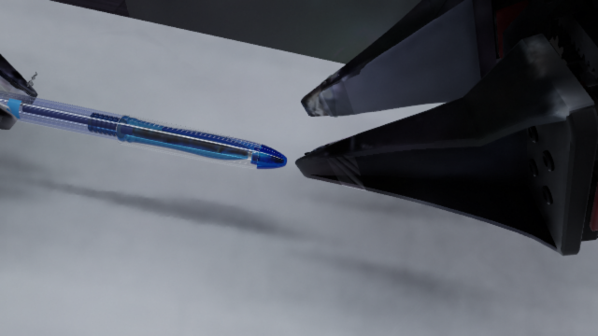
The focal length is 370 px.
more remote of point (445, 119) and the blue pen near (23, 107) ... blue pen near (23, 107)
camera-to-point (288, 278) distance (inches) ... 7
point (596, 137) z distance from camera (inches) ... 3
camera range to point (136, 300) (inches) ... 6
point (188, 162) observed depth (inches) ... 8
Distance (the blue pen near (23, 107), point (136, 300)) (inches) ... 3
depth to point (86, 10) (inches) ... 11
